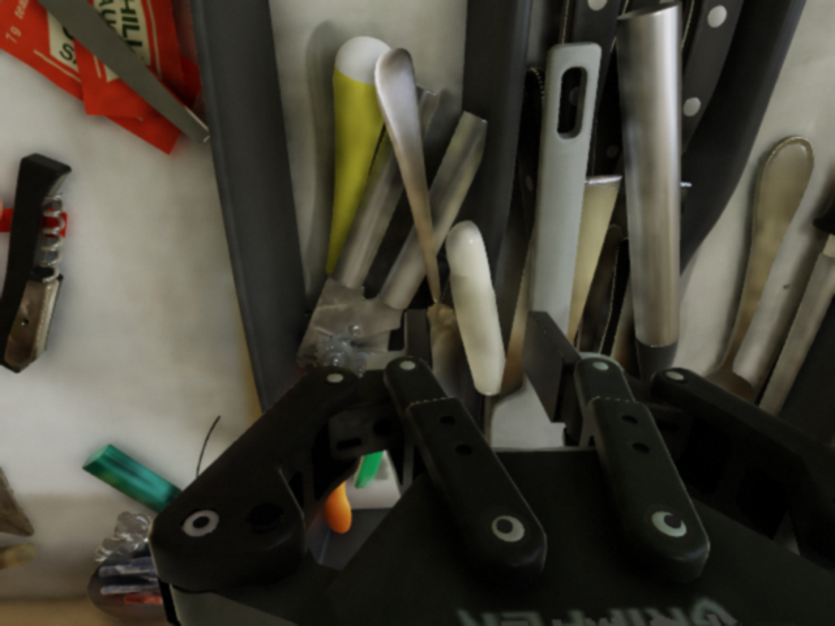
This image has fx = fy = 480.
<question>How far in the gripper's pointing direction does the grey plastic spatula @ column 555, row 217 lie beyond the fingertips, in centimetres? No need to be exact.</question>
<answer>~6 cm</answer>
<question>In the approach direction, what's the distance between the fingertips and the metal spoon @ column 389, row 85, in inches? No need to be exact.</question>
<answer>~2 in</answer>
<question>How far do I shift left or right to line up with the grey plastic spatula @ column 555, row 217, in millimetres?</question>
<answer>right: 44 mm</answer>
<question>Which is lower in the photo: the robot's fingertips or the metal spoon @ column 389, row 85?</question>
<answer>the robot's fingertips</answer>
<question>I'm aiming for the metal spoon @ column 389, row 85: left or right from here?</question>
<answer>left</answer>
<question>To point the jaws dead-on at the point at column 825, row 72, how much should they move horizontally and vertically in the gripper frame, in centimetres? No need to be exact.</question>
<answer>right: 17 cm, then up: 9 cm</answer>
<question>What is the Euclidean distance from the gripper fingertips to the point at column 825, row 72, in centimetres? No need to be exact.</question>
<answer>~21 cm</answer>
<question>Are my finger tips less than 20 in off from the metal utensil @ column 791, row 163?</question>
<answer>yep</answer>
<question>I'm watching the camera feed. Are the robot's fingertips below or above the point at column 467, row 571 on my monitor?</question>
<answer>above</answer>
